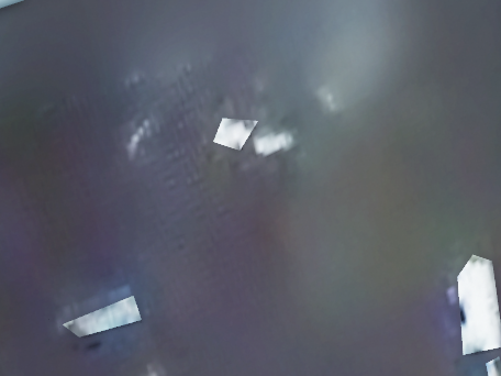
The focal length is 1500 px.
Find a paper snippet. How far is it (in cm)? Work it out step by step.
Pixel: (485, 312)
Opposite edges: (460, 306), (497, 301)
Size in the image = √((497 − 460)² + (306 − 301)²) = 37 px
Actual size ≈ 3.0 cm
Depth = focal length × actual size ÷ size in the image = 1500 × 3.0 ÷ 37 = 121.6 cm
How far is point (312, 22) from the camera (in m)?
1.439
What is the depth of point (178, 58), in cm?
144.2
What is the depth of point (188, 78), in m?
1.423
